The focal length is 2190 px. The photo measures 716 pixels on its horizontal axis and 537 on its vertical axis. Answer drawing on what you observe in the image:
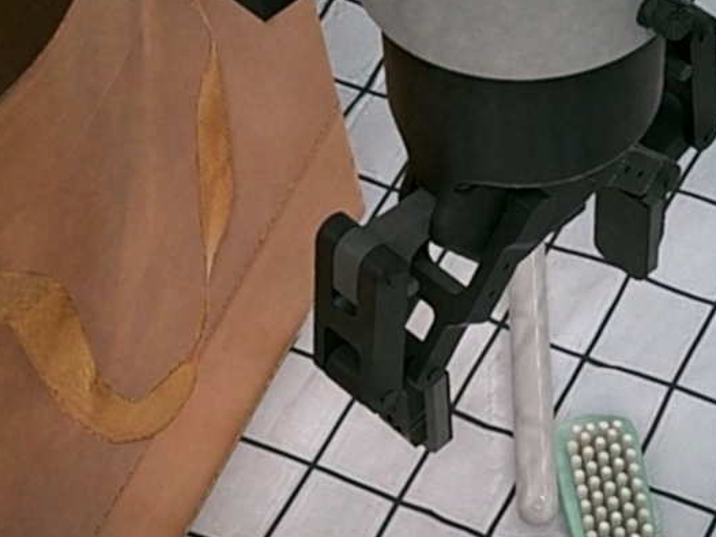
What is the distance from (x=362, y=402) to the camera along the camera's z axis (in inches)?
24.11

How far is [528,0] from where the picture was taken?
1.679 ft

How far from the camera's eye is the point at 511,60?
527mm

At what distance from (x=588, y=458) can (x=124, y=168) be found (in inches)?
9.71

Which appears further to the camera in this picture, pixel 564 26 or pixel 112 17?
pixel 112 17

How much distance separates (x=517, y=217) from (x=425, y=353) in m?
0.049

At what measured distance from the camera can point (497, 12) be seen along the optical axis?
51.6 cm

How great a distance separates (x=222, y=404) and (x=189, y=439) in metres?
0.027

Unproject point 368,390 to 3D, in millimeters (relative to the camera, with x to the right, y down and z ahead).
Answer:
(3, 34, 607)

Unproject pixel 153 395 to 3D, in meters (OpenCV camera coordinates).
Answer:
(-0.064, 0.040, 0.689)

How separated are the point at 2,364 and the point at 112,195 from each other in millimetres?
65

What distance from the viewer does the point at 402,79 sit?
567 mm

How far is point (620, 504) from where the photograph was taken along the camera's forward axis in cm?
83.4

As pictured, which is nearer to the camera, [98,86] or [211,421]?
[98,86]

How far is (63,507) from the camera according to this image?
73.6cm

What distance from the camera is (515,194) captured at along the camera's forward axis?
23.68 inches

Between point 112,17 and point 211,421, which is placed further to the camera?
point 211,421

